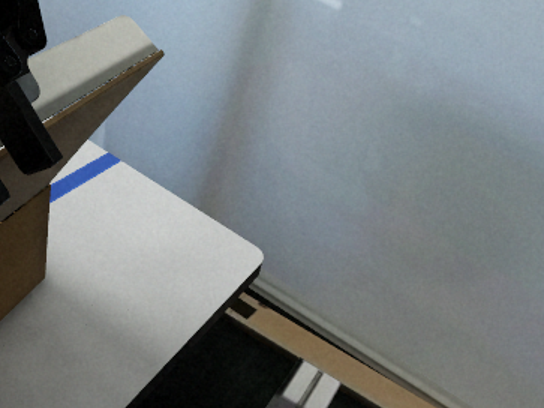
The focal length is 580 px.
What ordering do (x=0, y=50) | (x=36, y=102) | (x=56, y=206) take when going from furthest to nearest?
(x=56, y=206), (x=36, y=102), (x=0, y=50)

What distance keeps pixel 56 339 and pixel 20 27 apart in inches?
14.75

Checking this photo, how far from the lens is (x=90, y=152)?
0.765 m

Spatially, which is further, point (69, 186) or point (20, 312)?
point (69, 186)

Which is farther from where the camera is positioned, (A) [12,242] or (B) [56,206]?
(B) [56,206]

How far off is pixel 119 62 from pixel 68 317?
0.300 metres

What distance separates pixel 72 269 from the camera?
609 mm

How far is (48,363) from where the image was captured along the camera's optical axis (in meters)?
0.519

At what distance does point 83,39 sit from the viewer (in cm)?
34.8

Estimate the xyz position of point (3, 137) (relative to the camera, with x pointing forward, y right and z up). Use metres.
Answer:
(0.247, -0.116, 0.029)

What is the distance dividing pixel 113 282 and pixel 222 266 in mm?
131

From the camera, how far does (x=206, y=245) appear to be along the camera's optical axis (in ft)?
2.290

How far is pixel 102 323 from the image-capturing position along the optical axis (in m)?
0.569

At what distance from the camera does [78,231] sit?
2.138 ft

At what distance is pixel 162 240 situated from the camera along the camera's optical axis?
26.83 inches

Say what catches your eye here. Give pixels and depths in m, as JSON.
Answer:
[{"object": "long tan slab", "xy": [264, 326], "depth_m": 1.576}]

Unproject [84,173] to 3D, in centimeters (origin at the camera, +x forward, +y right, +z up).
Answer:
(72.9, -23.9, 3.9)

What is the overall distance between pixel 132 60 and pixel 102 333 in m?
0.297
